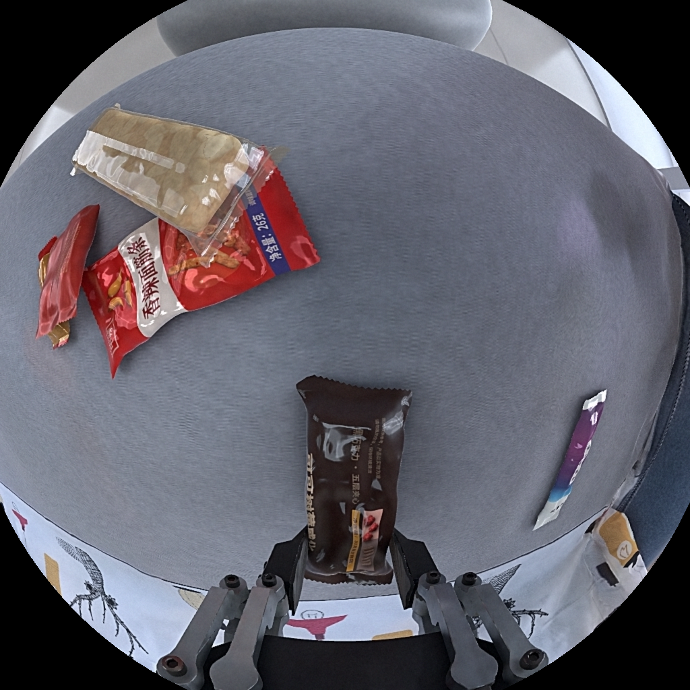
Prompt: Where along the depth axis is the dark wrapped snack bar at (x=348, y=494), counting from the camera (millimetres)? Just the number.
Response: 102

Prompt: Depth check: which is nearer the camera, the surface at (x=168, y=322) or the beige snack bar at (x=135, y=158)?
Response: beige snack bar at (x=135, y=158)

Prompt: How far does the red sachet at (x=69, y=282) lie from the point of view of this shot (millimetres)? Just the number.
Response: 72

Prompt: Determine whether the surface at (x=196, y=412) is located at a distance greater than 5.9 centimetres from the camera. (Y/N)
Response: Y

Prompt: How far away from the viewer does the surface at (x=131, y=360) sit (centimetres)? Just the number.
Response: 11

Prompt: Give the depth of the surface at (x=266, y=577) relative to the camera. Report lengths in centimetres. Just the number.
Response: 6

